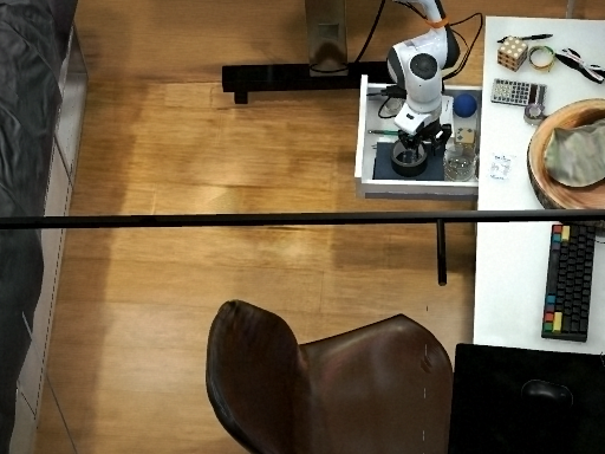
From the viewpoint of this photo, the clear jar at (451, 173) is 14.4 feet away.
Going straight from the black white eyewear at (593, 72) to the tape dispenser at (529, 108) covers 0.6 feet.
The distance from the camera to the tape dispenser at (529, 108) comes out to 13.8 feet.
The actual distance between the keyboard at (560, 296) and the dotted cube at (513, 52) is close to 2.2 feet.
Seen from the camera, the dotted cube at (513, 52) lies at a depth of 14.0 feet.
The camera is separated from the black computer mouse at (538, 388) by 12.4 feet.
